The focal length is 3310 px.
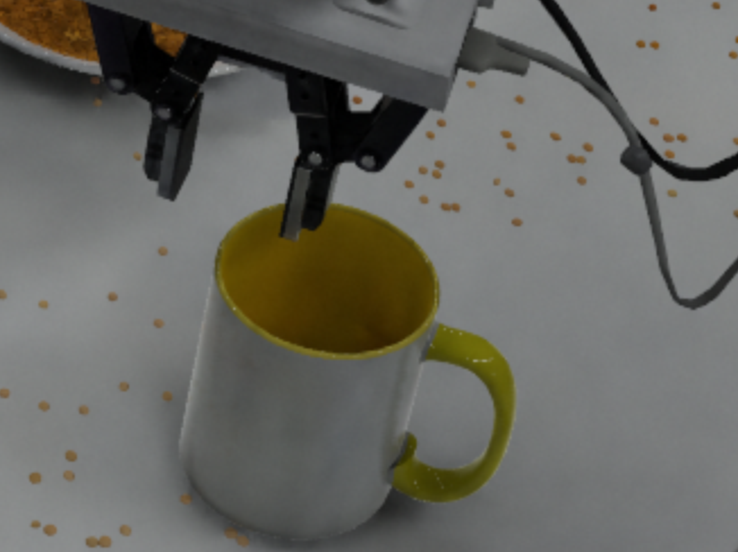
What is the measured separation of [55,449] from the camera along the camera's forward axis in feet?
4.063

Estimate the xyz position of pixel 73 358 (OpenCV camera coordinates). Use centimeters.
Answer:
(-11.4, 3.2, 127.4)

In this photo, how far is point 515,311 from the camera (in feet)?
4.388

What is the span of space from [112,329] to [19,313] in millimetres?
37

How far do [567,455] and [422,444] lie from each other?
57mm

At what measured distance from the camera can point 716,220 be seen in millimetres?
1400

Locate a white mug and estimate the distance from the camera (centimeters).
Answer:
(306, 442), 118.8 centimeters

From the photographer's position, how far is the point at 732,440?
4.283 ft

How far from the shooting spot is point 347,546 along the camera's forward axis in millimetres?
1229

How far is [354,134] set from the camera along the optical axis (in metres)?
1.136

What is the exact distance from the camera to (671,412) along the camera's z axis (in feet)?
4.299

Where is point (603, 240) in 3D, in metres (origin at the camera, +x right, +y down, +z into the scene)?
(0.097, -0.015, 1.378)

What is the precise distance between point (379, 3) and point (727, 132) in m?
0.477

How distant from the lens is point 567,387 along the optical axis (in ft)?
4.299
